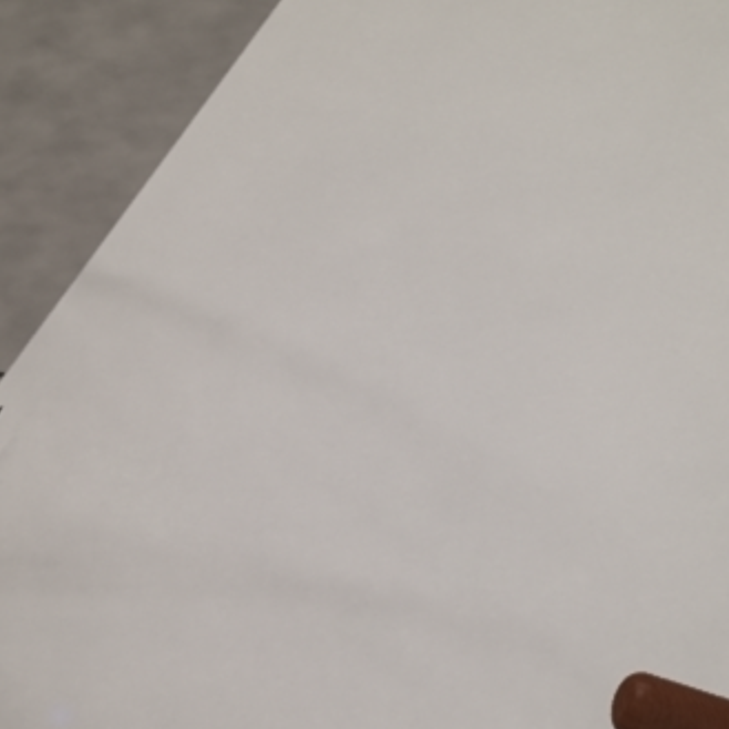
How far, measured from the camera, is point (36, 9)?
2018mm

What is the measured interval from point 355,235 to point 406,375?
52mm

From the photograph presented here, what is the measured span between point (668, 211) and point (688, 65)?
0.057 m

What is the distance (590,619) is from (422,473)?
2.32 inches

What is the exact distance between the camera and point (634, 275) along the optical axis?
37.33 inches

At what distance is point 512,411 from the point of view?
91.5cm

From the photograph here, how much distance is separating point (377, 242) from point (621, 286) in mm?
59

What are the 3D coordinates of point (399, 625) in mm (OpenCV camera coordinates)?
(7, 55, 865)

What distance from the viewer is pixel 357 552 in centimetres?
88.3

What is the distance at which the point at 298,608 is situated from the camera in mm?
871

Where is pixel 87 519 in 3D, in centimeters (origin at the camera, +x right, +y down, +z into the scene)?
(-6.0, 3.4, 89.5)

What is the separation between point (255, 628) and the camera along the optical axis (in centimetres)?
86.7

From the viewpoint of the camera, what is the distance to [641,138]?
987 mm

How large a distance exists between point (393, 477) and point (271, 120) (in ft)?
0.436

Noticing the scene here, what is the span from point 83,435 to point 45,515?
0.087ft

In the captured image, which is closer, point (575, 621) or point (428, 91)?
point (575, 621)

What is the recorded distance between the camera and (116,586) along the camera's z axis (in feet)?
2.883

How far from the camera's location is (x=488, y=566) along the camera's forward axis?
2.879ft

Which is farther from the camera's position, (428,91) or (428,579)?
(428,91)

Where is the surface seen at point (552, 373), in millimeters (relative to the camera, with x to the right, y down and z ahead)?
(42, 2, 924)
